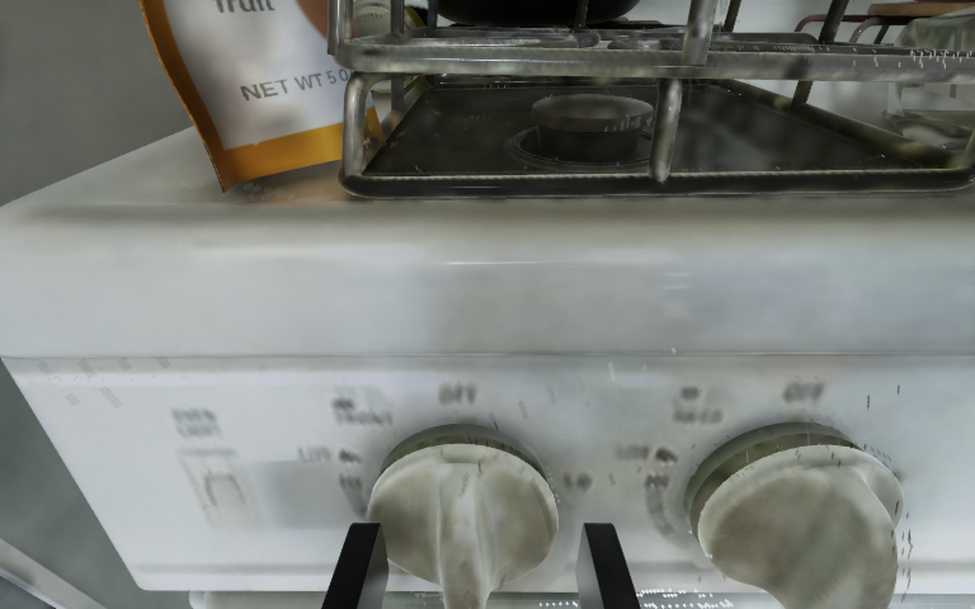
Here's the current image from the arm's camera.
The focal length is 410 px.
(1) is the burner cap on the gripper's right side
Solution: Yes.
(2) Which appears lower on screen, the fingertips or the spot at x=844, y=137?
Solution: The fingertips.
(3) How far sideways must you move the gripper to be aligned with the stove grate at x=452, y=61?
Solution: Left 0.8 cm.
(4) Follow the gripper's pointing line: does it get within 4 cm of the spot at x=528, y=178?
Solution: No.
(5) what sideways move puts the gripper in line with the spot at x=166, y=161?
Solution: Left 10.5 cm.
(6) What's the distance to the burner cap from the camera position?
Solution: About 20.1 cm.
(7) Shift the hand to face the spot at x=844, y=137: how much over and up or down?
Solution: Right 16.2 cm / up 8.8 cm.
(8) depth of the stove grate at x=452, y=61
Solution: About 11.7 cm.
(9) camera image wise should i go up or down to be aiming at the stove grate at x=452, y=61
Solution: Up.
